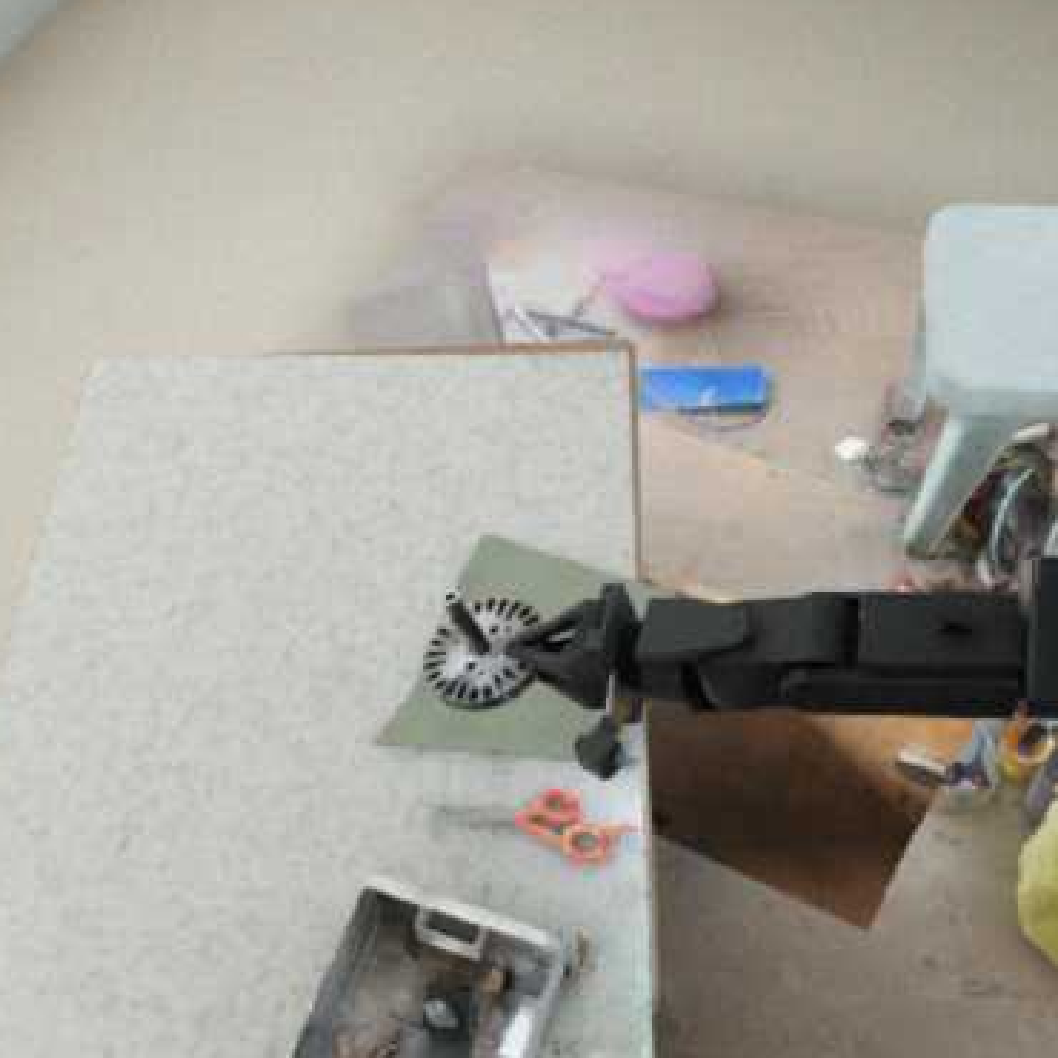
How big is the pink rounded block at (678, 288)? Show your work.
Physical size ≈ 18.4 cm
Opposite edges: (621, 288), (714, 288)
Size in the image = 714 − 621 = 93 px
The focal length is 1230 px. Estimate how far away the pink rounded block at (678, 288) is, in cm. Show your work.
Distance = focal length × physical size / size in the image = 1230 × 18.4 / 93 = 243.4 cm
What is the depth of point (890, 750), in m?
1.238
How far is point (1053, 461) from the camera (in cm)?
205.4
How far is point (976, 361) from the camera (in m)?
1.768
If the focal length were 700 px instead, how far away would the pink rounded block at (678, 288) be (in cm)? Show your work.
Distance = focal length × physical size / size in the image = 700 × 18.4 / 93 = 138.5 cm
